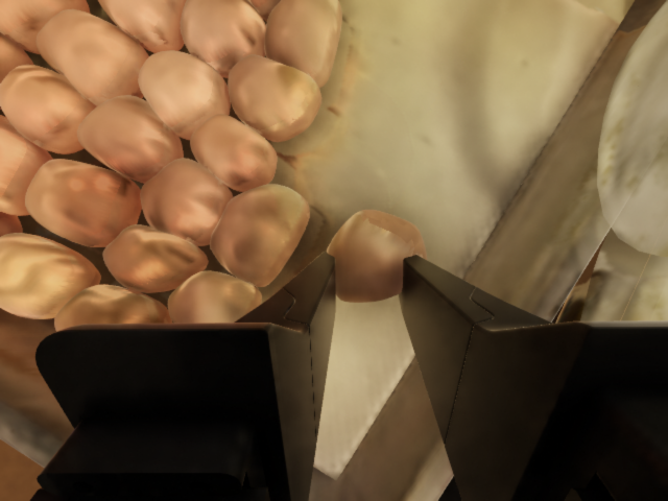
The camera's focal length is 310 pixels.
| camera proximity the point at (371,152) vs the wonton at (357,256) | The wonton at (357,256) |
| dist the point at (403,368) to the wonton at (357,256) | 6 cm |
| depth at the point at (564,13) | 15 cm |
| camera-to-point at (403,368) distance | 13 cm |
